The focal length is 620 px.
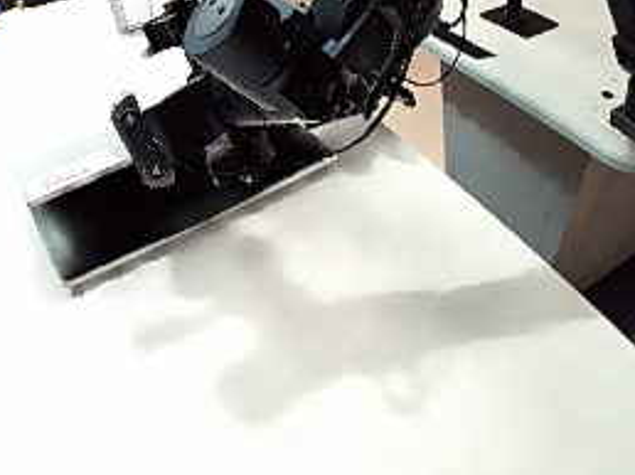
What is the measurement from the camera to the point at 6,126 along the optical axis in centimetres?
80.7

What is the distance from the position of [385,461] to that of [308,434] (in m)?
0.061

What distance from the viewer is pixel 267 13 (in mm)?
371

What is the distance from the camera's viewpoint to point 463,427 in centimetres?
44.6

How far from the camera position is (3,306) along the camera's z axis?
0.552 m

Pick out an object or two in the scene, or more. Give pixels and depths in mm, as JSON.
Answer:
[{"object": "clear container", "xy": [131, 20], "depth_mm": 960}]

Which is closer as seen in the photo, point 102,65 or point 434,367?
point 434,367

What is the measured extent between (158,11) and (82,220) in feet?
2.001

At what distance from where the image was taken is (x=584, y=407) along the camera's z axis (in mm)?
446

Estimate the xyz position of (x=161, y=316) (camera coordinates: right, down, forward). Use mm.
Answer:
(-137, 72, 540)

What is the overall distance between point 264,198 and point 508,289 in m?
0.269

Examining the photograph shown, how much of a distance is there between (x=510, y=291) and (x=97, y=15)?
941mm

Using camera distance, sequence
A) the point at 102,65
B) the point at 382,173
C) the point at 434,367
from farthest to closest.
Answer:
the point at 102,65
the point at 382,173
the point at 434,367

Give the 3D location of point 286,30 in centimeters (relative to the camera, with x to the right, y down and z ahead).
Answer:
(-1.7, -13.2, 38.4)

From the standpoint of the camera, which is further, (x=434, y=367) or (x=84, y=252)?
(x=84, y=252)

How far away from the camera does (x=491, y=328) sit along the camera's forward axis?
1.673ft

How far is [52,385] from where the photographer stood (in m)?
0.485

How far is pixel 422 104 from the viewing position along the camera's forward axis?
213.4 centimetres
